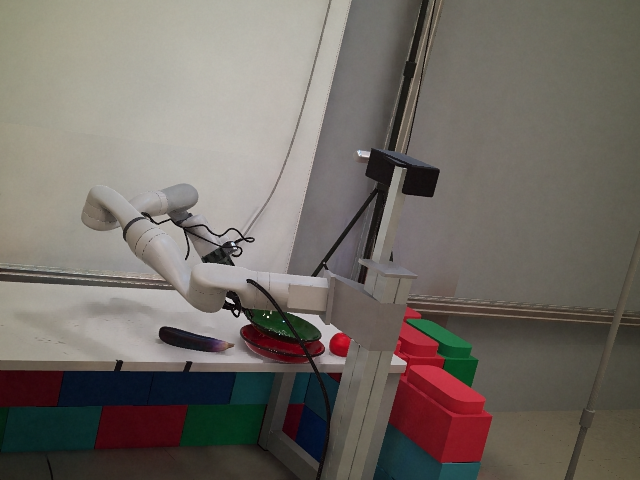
[request] Of the purple eggplant seen at (213, 346) and the surface at (201, 400), which is a longer way from the camera?
[reply] the surface at (201, 400)
[request] Of the surface at (568, 49) and the red block seen at (450, 408), which is a longer way from the camera?
[reply] the surface at (568, 49)
[request] Of the surface at (333, 302) and the light stand seen at (368, 249), which is a longer way from the camera?
[reply] the light stand seen at (368, 249)
[request] Of the surface at (555, 168) and the surface at (285, 227), which is a longer way from the camera?
[reply] the surface at (555, 168)
[request] Of the surface at (192, 433) and the surface at (569, 102), which is a longer way from the camera?
[reply] the surface at (569, 102)
[request] Please estimate how far the purple eggplant seen at (213, 346) lies from the light stand seen at (368, 249).
[reply] 80 centimetres
